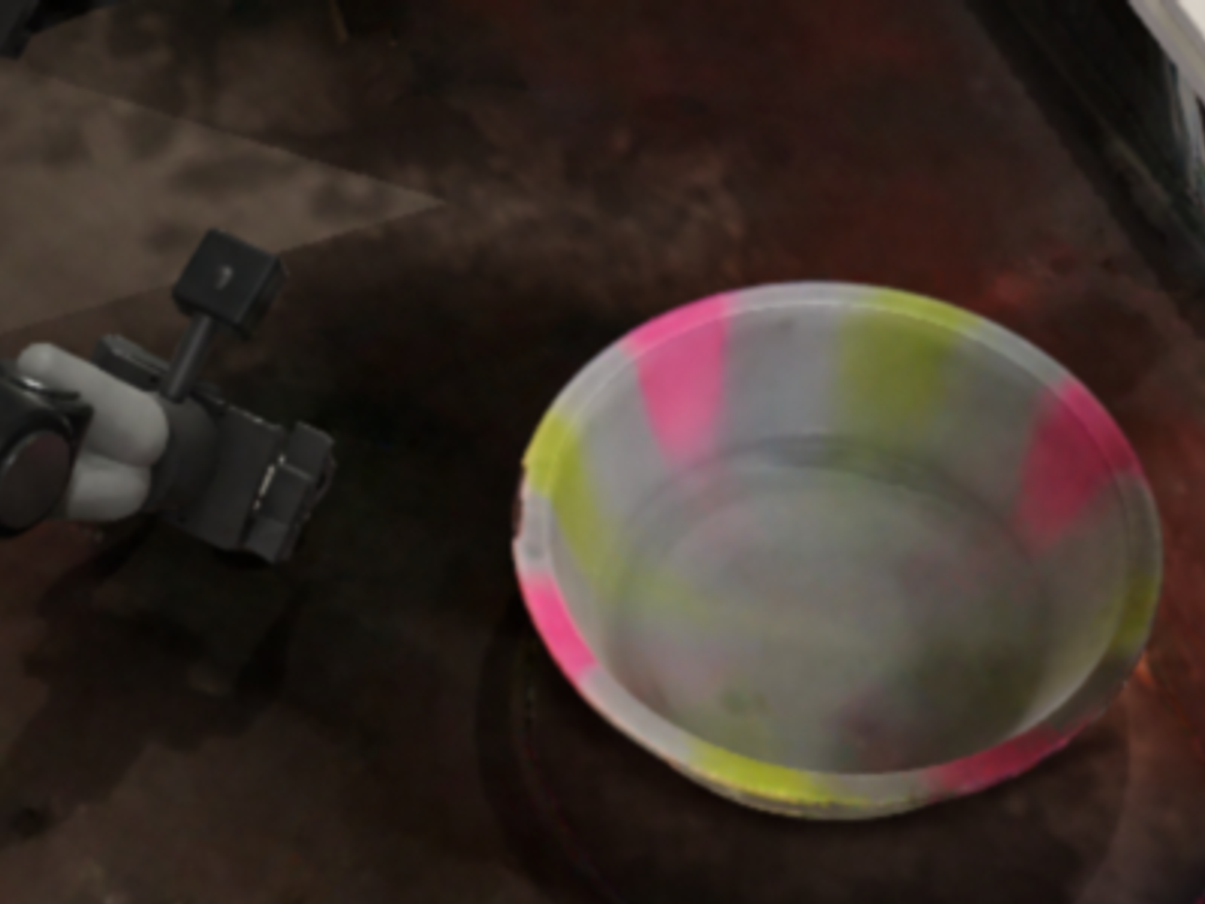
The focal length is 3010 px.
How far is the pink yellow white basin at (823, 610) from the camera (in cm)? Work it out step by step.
True size ≈ 31.7 cm
Opposite edges: (536, 629), (1141, 461)
Size in pixels = √((1141 - 536)² + (629 - 461)²) = 628 px
Depth = focal length × true size / size in pixels = 3010 × 31.7 / 628 = 151.9 cm
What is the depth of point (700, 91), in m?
1.793
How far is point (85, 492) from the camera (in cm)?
140.4
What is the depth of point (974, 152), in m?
1.764
